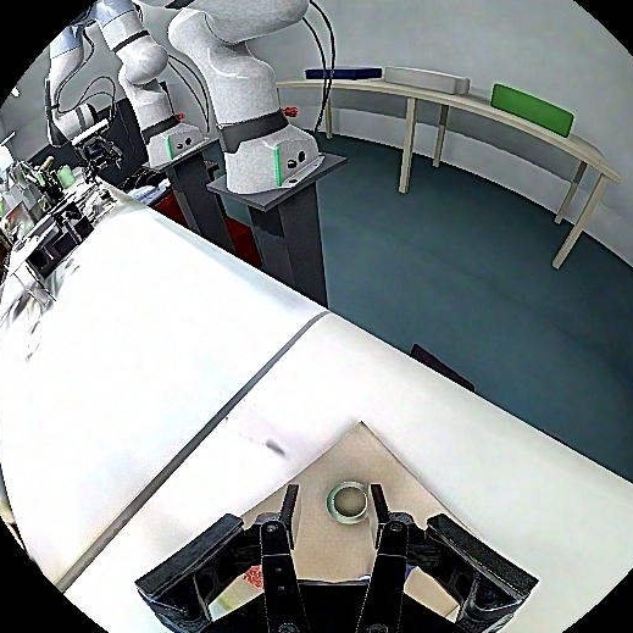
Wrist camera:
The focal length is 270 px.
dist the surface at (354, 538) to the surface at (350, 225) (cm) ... 171.1
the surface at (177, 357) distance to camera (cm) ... 27.2
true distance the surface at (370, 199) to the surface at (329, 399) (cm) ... 190.2
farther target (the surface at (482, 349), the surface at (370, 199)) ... surface at (370, 199)
